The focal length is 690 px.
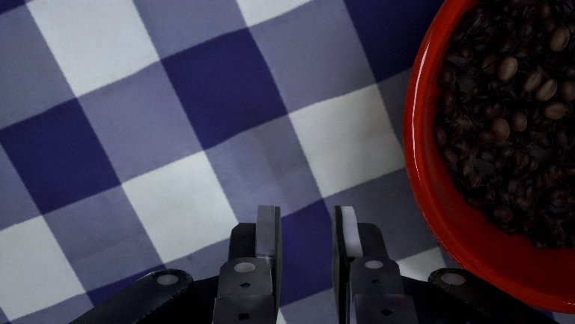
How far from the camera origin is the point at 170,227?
0.321 m

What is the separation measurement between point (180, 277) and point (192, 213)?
6.18 inches

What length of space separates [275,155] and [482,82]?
9.5 centimetres

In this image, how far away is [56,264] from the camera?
325 millimetres

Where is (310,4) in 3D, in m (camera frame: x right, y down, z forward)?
(0.010, -0.066, 0.291)

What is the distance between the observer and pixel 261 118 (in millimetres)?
306

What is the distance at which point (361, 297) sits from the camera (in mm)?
145

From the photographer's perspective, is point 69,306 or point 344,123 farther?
point 69,306

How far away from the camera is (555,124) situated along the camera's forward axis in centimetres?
28.9

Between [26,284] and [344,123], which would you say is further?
[26,284]

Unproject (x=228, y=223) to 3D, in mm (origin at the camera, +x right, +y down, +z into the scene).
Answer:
(-27, 29, 321)

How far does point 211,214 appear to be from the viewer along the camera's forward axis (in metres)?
0.319

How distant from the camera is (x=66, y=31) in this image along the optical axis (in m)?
0.292

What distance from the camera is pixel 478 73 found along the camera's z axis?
0.929ft

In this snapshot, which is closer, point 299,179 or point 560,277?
point 560,277

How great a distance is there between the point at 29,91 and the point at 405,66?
0.539ft

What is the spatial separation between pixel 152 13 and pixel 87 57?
0.034 meters

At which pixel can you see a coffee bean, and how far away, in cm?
[526,82], 27.9 cm
